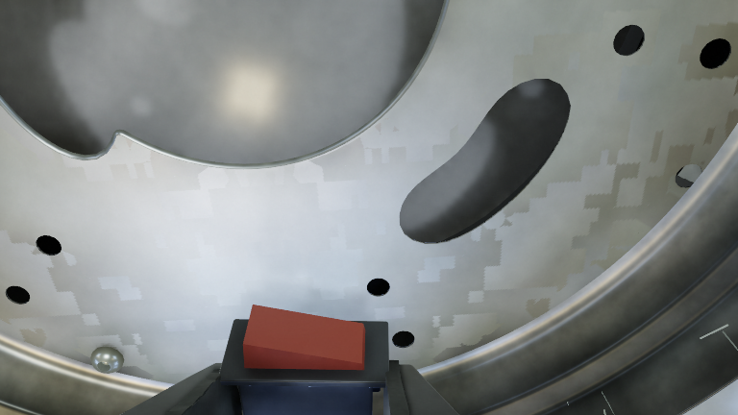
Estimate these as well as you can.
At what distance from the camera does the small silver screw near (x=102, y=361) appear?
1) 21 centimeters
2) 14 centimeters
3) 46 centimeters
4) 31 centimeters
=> 2
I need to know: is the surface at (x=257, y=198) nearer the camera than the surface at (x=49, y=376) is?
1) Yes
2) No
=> 1
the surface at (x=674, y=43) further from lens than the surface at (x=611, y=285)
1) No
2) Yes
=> 1
